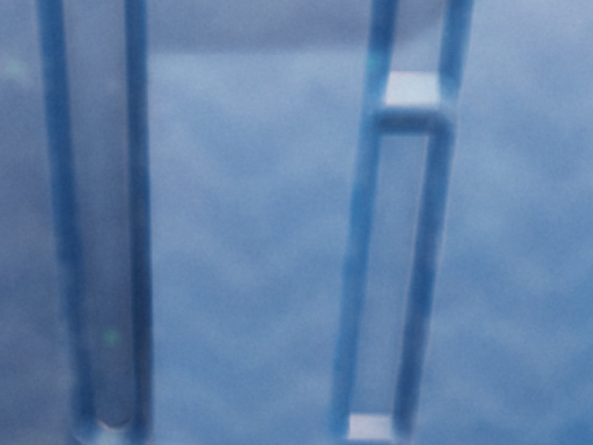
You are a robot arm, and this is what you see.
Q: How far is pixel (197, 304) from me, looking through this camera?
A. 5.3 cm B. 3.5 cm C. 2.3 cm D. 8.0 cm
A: D.
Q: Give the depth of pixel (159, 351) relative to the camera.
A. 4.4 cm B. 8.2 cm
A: B.
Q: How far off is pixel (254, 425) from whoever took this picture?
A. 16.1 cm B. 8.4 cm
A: B.
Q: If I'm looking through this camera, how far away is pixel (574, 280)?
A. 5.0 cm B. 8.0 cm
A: B.
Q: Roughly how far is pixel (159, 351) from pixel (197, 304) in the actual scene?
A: 0.5 cm
